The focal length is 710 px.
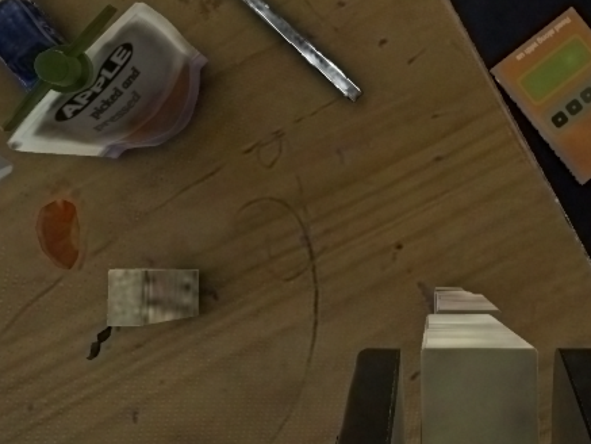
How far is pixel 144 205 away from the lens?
419 millimetres

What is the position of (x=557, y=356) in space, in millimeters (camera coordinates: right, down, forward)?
(40, 21, 103)

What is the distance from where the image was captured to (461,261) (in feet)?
1.253

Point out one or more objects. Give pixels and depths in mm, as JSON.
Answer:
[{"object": "food pouch", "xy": [131, 99], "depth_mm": 350}, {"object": "wooden block", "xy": [135, 309], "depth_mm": 336}, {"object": "picture book", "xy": [563, 91], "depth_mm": 881}]

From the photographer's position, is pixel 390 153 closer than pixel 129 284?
No

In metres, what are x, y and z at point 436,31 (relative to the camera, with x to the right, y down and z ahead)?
(0.079, -0.108, 0.392)

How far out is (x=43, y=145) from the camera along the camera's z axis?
13.39 inches

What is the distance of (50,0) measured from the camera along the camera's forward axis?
1.434 ft

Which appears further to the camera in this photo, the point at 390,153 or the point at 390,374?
the point at 390,153

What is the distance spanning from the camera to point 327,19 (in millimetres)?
405

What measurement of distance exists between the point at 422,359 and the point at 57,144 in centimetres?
29.2

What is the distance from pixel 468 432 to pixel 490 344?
0.012m

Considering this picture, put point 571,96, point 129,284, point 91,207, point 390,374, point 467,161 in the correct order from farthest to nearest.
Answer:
point 571,96 > point 91,207 > point 467,161 > point 129,284 > point 390,374

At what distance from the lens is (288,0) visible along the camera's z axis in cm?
41.0

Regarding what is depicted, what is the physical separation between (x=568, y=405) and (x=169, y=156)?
13.62 inches

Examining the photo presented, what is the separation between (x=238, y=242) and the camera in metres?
0.407

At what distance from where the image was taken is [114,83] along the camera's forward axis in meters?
0.333
